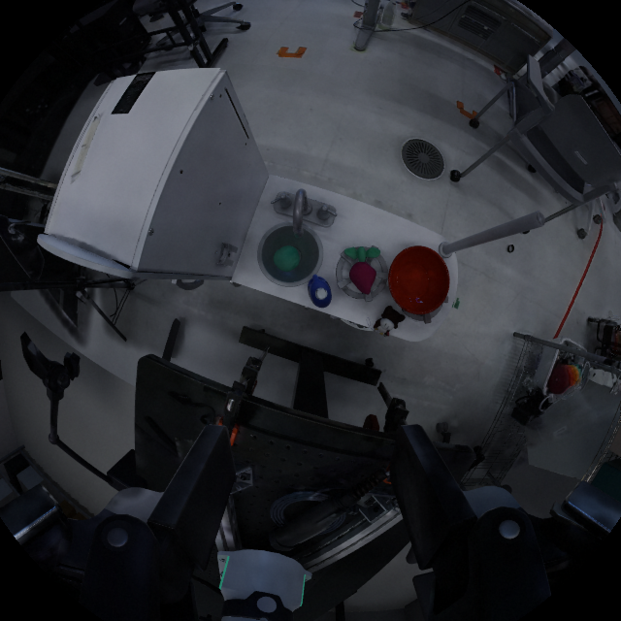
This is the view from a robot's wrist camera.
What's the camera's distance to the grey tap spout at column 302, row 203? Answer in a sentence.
From the lens, the grey tap spout at column 302, row 203 is about 45.5 centimetres away.
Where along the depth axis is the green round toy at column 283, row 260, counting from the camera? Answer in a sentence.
The image puts the green round toy at column 283, row 260 at a depth of 63.1 centimetres.
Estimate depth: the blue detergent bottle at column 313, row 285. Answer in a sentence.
The blue detergent bottle at column 313, row 285 sits 53.3 centimetres from the camera.
